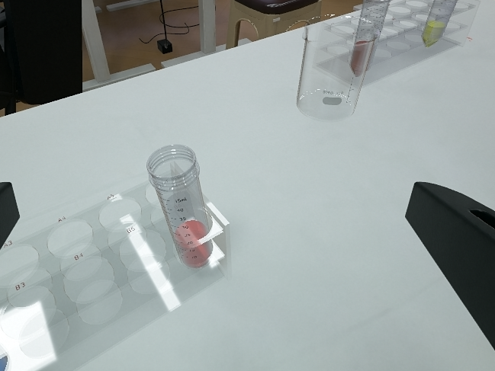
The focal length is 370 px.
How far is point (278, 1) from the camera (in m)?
1.405
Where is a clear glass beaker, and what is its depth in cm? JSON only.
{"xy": [326, 100], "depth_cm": 41.8}
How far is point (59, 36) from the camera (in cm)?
97.8
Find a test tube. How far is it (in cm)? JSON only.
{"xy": [165, 167], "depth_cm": 24.1}
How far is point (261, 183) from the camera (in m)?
0.371
